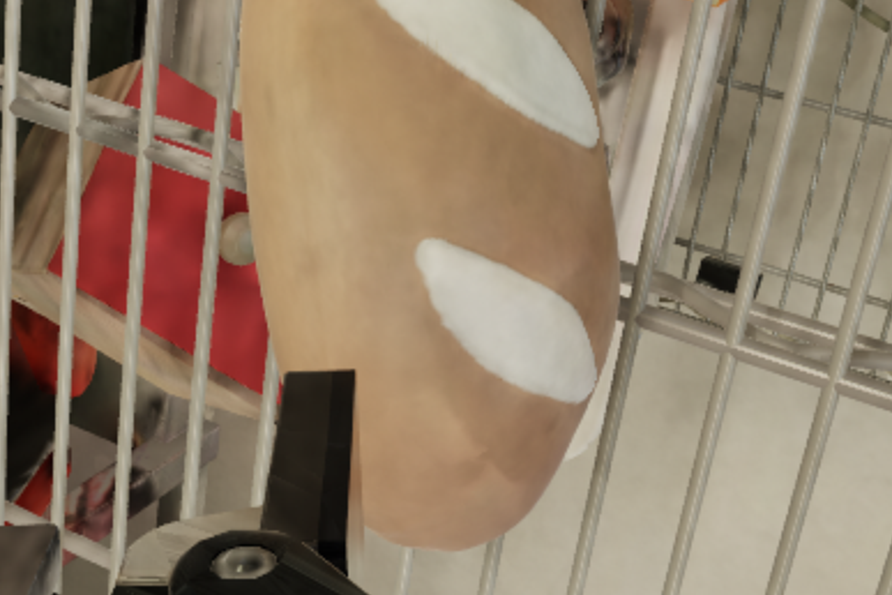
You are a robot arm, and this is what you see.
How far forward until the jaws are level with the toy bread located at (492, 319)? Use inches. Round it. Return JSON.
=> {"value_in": 3}
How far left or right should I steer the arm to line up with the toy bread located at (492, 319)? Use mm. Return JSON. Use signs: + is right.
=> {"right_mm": -18}
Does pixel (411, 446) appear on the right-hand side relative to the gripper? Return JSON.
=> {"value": false}
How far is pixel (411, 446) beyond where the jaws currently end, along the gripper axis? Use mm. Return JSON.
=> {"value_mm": 88}
